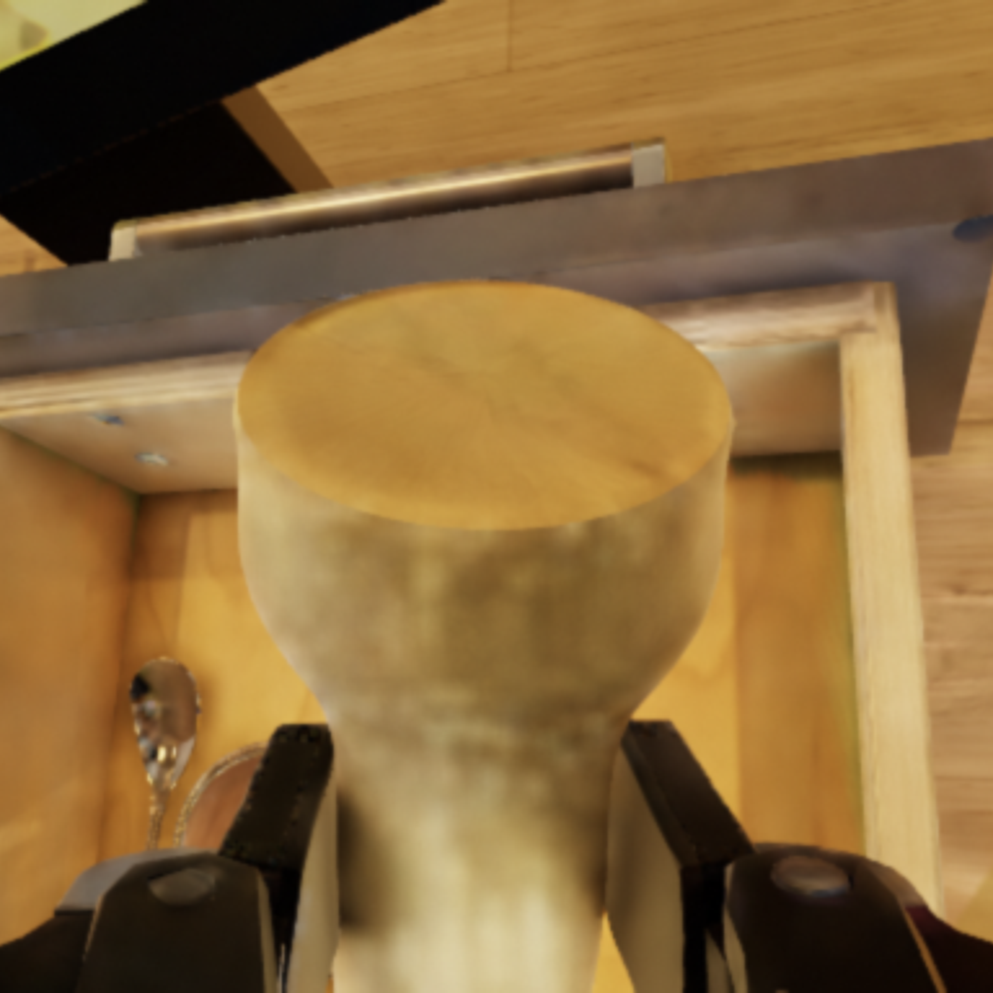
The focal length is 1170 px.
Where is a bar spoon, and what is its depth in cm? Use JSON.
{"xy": [166, 746], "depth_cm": 39.1}
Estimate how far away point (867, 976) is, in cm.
6.8
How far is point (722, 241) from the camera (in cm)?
25.9
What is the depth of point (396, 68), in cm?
121.6
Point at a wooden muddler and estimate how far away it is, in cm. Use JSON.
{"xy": [389, 523], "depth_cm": 7.7}
